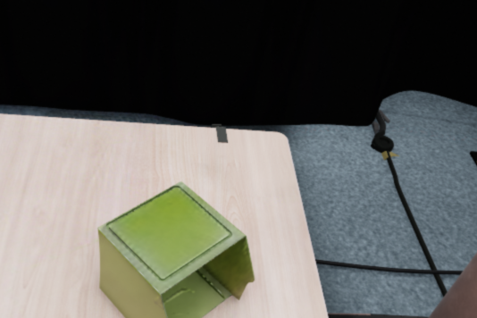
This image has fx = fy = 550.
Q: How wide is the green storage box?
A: The green storage box is roughly 18.6 centimeters across.
